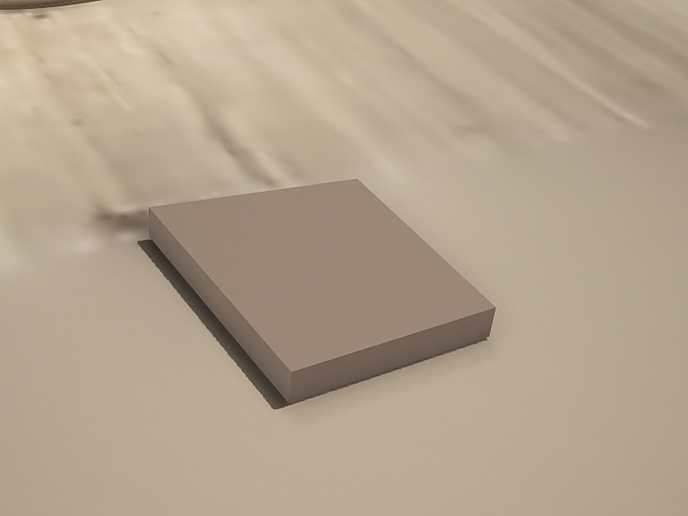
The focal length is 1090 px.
Question: Estimate depth: the flat grey-brown box at [391, 305].
Answer: 22.6 centimeters

Question: Estimate depth: the surface at [346, 295].
Answer: 22.8 centimeters

Question: Estimate depth: the surface at [408, 253].
Answer: 24.2 centimeters

Question: Estimate depth: the surface at [327, 251].
Answer: 24.0 centimeters

